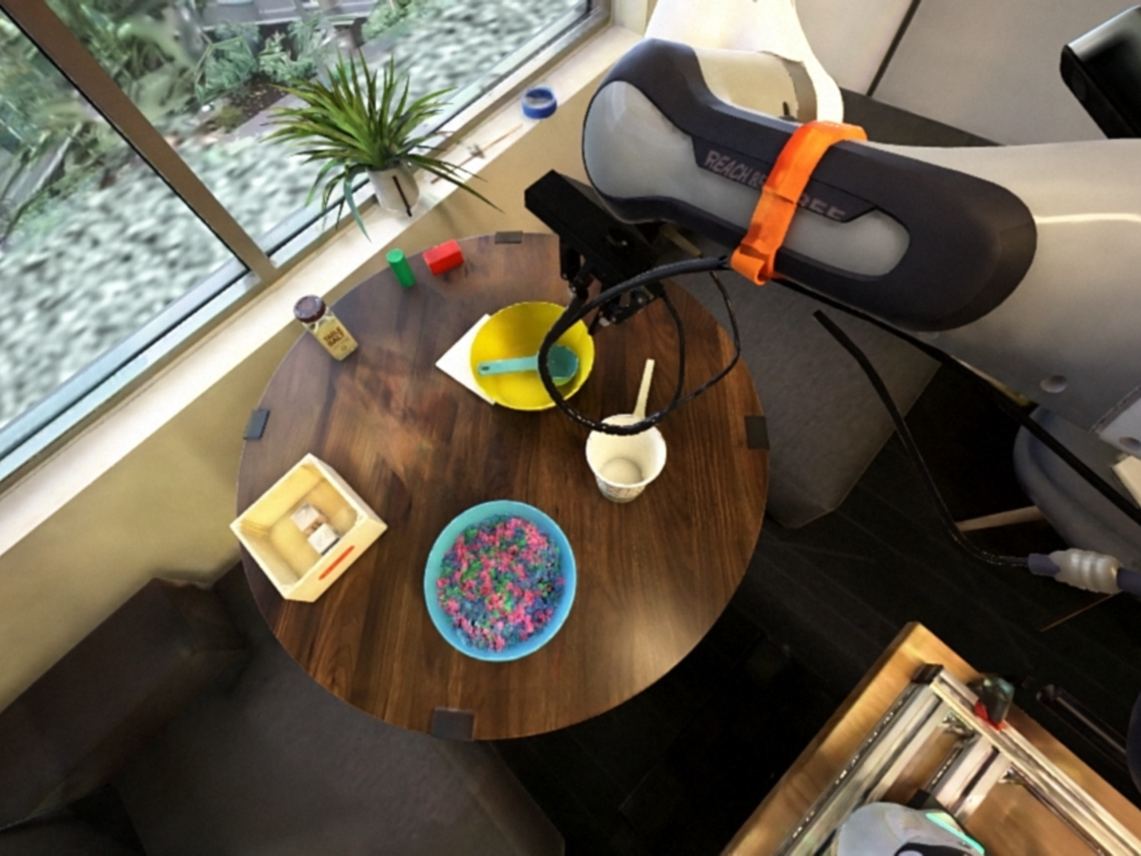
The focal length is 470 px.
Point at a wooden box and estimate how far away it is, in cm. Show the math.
Position in the image: (280, 541)
Endpoints: (268, 490), (344, 570)
Size in pixels = √((344 - 268)² + (570 - 490)²) = 110 px
True size ≈ 14.4 cm
Distance = focal length × true size / size in pixels = 470 × 14.4 / 110 = 61.5 cm
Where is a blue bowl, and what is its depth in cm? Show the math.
Position in the image: (458, 526)
Endpoints: (500, 501), (500, 660)
Size in pixels = 660 - 501 = 159 px
True size ≈ 17.4 cm
Distance = focal length × true size / size in pixels = 470 × 17.4 / 159 = 51.4 cm
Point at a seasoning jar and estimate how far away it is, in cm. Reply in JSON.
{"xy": [325, 333], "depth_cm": 70.4}
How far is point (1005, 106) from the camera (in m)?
1.16
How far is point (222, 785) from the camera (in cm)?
108.0
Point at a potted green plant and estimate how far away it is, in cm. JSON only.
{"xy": [347, 134], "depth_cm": 96.6}
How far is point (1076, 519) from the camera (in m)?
1.09
